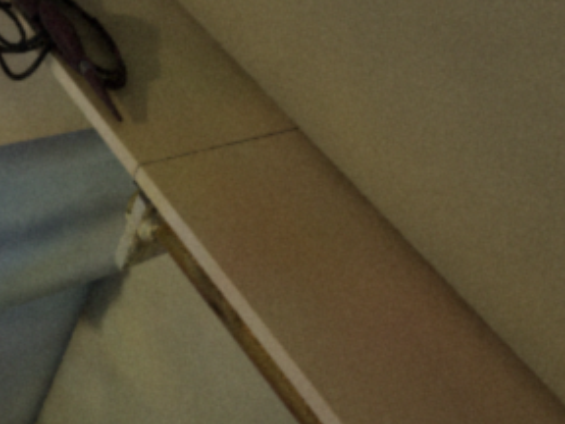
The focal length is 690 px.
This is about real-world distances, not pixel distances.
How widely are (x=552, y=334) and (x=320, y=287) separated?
0.239 m

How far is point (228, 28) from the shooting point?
960 millimetres

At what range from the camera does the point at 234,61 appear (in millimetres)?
961

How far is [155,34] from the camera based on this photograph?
92.5 centimetres

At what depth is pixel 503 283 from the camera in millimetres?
780

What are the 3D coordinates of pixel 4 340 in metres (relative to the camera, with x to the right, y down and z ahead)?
(-0.546, 0.253, 1.287)

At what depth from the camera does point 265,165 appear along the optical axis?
0.827 m

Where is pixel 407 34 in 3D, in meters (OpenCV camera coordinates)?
(0.127, -0.187, 0.791)

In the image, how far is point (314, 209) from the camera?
810mm

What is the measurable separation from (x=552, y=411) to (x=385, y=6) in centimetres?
45.6

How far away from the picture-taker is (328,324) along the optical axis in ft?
2.263

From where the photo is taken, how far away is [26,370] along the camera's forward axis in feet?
4.764

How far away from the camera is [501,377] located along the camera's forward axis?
748mm

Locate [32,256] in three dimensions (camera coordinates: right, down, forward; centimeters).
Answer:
(-38.2, 6.7, 101.2)
